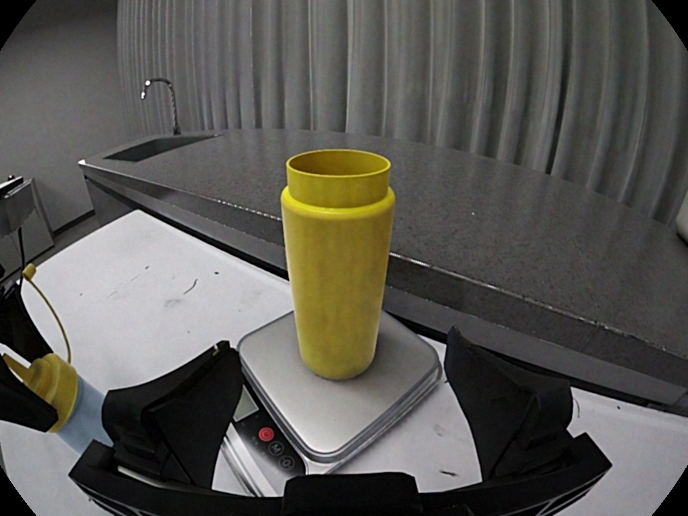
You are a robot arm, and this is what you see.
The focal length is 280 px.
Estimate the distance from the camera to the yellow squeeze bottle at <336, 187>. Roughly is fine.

Estimated at 12 centimeters.

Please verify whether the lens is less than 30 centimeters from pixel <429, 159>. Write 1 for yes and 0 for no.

0

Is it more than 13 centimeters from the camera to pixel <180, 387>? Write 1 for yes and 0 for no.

0

